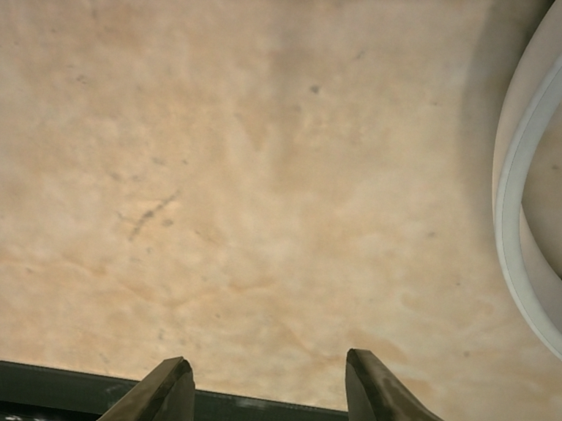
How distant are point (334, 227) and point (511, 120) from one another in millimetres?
82

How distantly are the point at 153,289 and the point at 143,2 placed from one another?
4.70 inches

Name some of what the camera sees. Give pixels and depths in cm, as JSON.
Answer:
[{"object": "white headphones", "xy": [514, 248], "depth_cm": 20.8}]

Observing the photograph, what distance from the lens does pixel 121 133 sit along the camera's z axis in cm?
23.3

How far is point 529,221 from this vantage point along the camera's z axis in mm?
241

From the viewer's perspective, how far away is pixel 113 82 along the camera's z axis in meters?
0.22

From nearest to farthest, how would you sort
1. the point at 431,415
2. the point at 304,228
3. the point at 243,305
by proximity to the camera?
the point at 431,415, the point at 304,228, the point at 243,305

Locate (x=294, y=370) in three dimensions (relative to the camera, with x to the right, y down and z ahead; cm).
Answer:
(0.6, 7.1, 29.6)

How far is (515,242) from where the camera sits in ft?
0.68

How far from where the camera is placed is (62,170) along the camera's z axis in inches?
9.60

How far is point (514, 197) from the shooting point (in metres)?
0.20

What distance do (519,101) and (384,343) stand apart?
131 mm

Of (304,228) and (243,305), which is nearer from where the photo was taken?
(304,228)

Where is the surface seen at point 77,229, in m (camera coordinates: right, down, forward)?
(-0.079, 0.007, 0.259)

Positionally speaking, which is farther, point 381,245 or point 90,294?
point 90,294

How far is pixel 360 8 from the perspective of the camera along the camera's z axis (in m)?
0.20

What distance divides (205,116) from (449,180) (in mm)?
88

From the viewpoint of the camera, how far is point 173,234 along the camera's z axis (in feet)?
0.84
